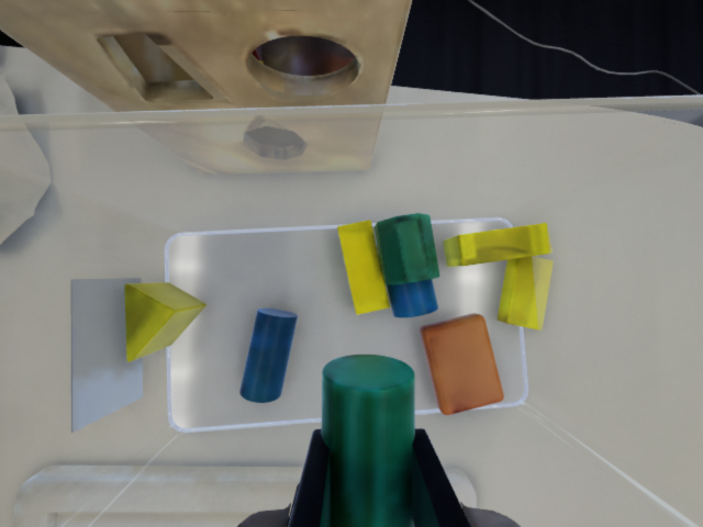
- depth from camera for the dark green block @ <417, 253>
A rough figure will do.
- Approximately 17 centimeters.
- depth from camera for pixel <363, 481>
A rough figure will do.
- Approximately 7 centimeters.
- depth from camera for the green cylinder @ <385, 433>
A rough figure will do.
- Approximately 7 centimeters.
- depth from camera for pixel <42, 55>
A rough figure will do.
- Approximately 9 centimeters.
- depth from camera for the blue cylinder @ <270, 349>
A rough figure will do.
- Approximately 17 centimeters.
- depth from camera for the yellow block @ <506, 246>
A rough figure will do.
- Approximately 18 centimeters.
